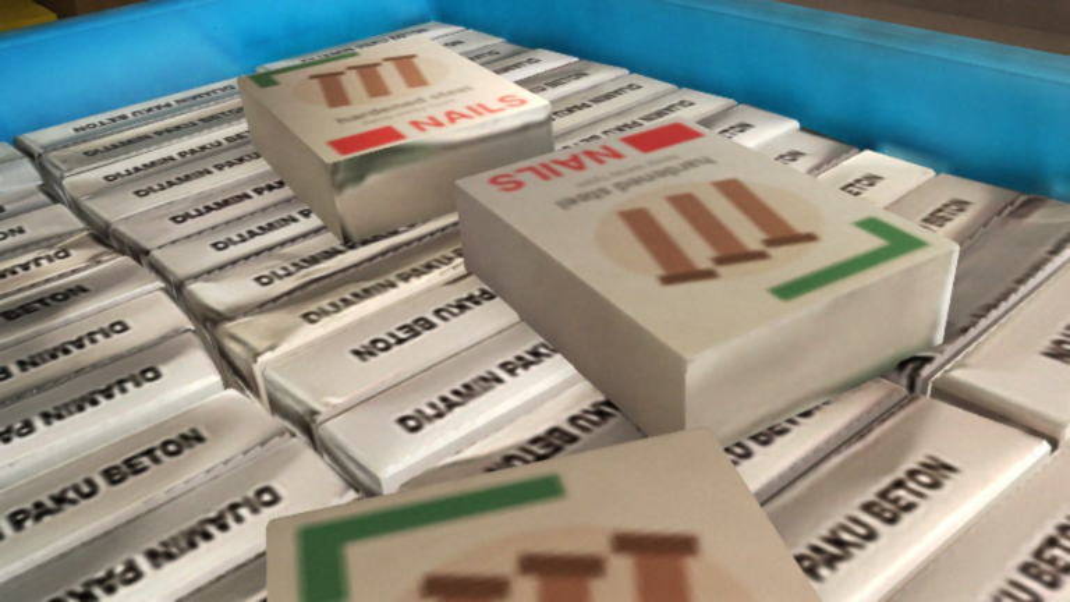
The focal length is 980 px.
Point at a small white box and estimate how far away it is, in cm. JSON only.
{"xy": [817, 291], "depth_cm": 18.1}
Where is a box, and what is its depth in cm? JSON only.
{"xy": [445, 121], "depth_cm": 26.9}
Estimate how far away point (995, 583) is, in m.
0.150
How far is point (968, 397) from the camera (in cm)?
18.9
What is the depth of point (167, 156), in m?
0.331
